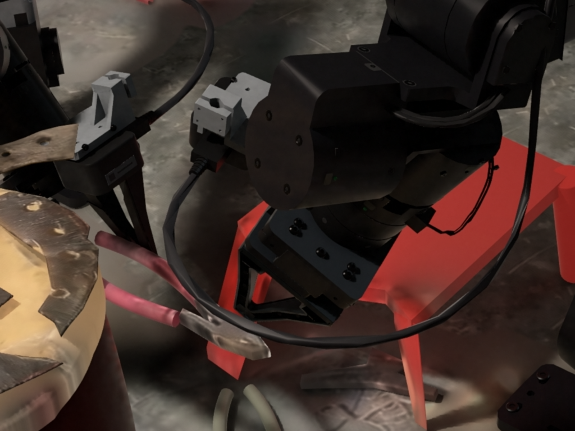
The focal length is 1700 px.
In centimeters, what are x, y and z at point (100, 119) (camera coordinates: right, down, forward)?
(-11.7, -6.0, 106.6)

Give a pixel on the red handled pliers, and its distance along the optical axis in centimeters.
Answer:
[212,329], 108.5 centimeters

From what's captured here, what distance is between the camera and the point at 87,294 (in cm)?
82.0

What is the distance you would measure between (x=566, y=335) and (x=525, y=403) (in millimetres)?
127

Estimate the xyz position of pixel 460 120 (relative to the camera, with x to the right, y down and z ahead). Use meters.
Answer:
(0.083, -0.046, 0.819)

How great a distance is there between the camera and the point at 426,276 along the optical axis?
1.17m

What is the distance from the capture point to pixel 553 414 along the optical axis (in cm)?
119.7

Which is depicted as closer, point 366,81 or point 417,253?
point 366,81

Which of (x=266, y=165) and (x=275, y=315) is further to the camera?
(x=275, y=315)

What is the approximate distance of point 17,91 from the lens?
1.10 metres

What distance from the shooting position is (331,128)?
80.9 centimetres

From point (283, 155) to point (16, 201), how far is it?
0.16 meters

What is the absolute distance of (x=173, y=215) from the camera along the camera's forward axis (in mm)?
895

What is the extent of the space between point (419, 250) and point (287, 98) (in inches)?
15.79

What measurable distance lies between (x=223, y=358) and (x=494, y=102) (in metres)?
0.49

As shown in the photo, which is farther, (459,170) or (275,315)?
(275,315)

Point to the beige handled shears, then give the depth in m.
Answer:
[264,404], 1.224 m

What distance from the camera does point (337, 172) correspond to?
2.665ft

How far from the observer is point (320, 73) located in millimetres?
810
